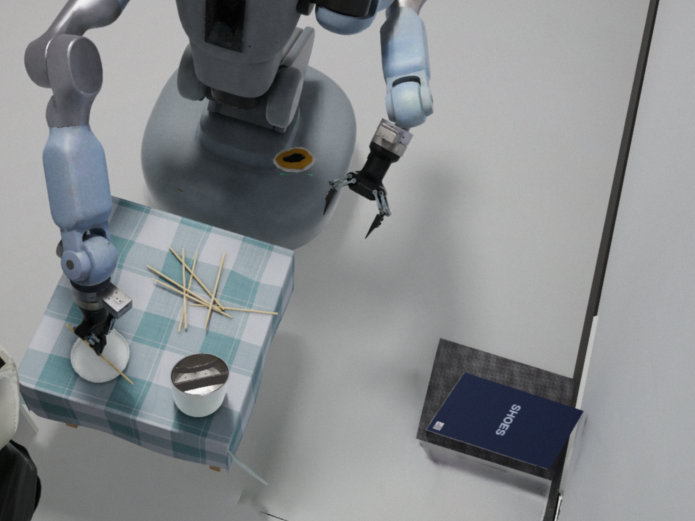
The white container near <199, 371> and point <209, 19> sit about 0.71 m from each other.
From the look of it, the navy shoe box near <467, 416> is 2.28 m from the camera.
Point <460, 368> has a depth from the camera of 2.45 m.
The camera is separated from point <529, 390> by 2.45 m.
The white container near <199, 371> is at a depth of 1.85 m.
